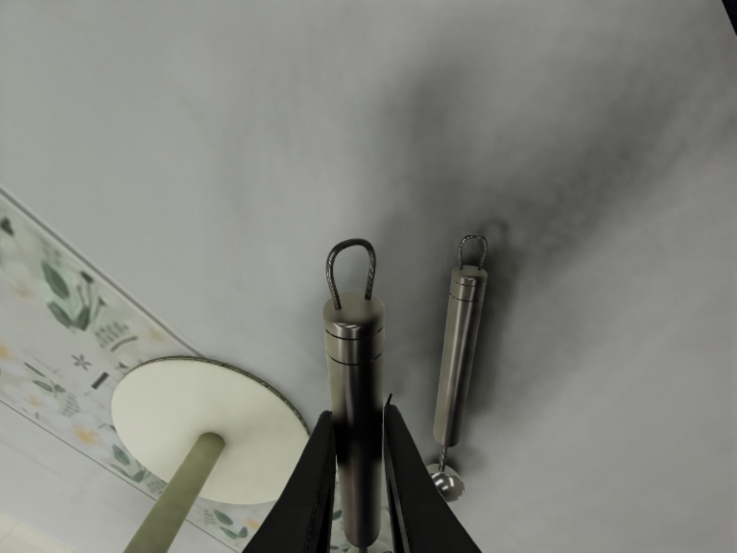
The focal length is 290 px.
Question: i need the depth for the steel kitchen utensil located at 360,441
Answer: 8.1 cm.

Question: What's the camera's distance to the white utensil rack located at 224,458?
Answer: 20.9 cm.

Question: How far is the white utensil rack located at 224,458 located from the steel kitchen utensil located at 360,441?
Answer: 18.5 cm.

Question: Is the spot at 665,336 more remote from the camera than the spot at 142,414?
Answer: No.

Question: With the spot at 704,239 as zero, what's the depth of the spot at 117,216?
Answer: 2.1 cm.

Question: Tell me which of the spot at 670,347 and the spot at 700,137 sits nearer to the lens.
Answer: The spot at 700,137.

Question: What's the camera's distance to the spot at 285,158?
Answer: 12.6 cm.

Question: Calculate the distance from the spot at 704,239 to the spot at 665,336.
Answer: 5.0 cm.

